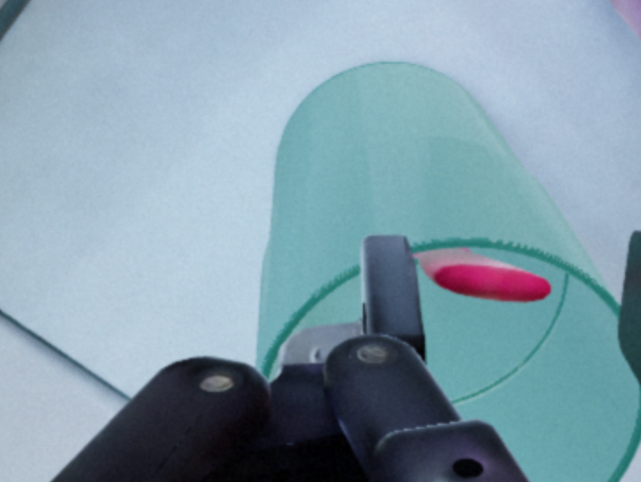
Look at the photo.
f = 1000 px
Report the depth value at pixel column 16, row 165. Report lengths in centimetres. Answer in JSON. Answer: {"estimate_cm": 31.8}
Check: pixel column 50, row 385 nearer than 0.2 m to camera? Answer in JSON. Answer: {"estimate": false}
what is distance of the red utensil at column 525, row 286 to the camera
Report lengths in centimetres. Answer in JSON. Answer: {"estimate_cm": 16.0}
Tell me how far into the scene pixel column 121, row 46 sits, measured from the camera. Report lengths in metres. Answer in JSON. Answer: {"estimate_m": 0.303}
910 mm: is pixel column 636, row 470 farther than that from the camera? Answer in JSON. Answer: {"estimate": false}
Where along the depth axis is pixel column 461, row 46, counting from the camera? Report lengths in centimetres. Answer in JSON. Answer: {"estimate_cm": 30.5}
